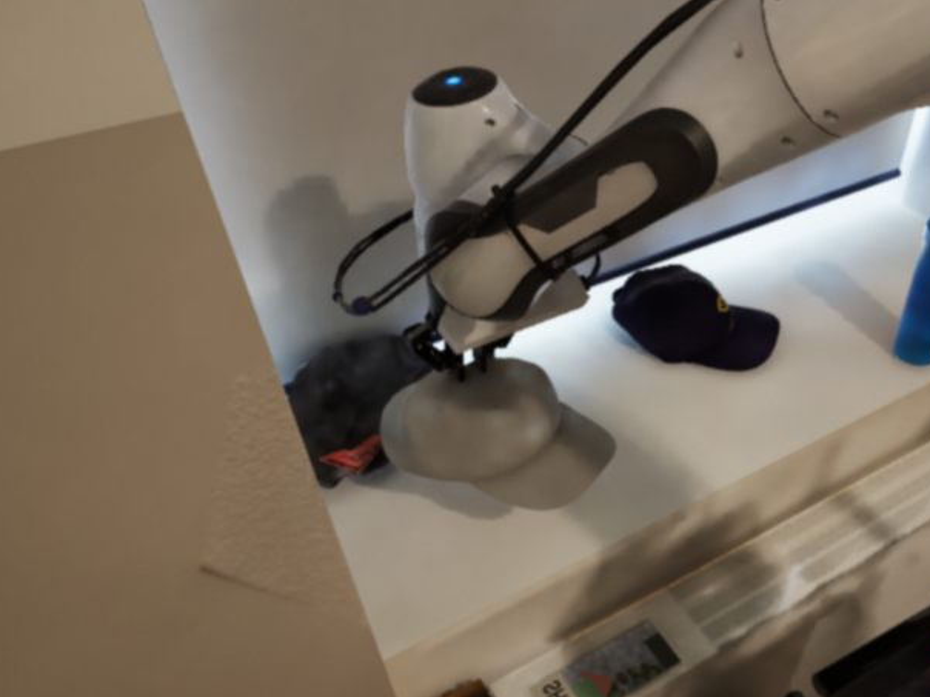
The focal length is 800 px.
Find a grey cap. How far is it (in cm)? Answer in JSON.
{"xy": [502, 405], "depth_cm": 87.9}
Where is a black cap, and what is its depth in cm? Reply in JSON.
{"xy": [672, 306], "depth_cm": 117.6}
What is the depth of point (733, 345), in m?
1.207
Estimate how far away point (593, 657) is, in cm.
102.0
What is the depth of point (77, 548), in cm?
57.5
